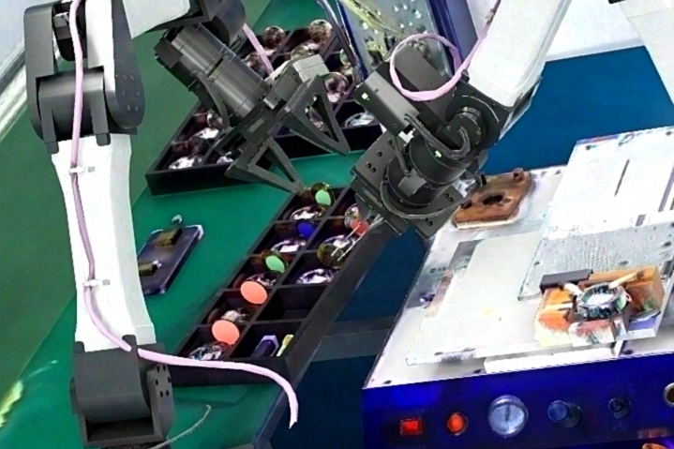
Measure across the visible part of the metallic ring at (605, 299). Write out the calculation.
True size ≈ 5.2 cm
Edges: (576, 306), (628, 294)
Size in the image = √((628 - 576)² + (306 - 294)²) = 53 px
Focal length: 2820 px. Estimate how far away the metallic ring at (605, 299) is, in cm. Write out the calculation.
Depth = focal length · true size / size in the image = 2820 · 5.2 / 53 = 276.7 cm
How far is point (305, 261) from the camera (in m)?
2.98
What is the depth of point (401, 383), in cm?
287.3
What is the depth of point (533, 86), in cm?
257.7
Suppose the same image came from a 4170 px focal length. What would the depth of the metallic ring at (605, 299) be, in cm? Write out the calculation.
Depth = focal length · true size / size in the image = 4170 · 5.2 / 53 = 409.1 cm
